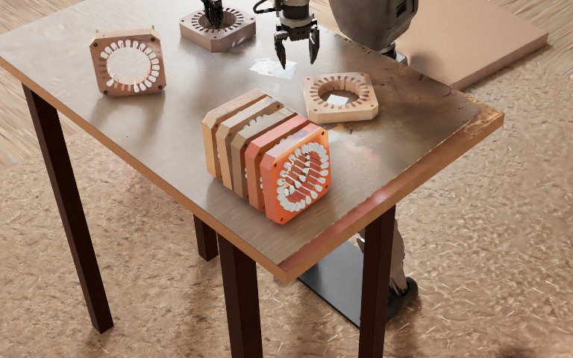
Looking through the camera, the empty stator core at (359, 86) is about 1.47 m away.
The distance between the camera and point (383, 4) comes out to 1.59 m.
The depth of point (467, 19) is 3.26 m.
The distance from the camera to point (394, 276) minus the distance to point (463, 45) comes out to -1.06 m.
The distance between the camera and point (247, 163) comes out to 1.18 m.
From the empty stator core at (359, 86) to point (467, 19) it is 1.96 m.
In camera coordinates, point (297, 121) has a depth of 1.21 m.
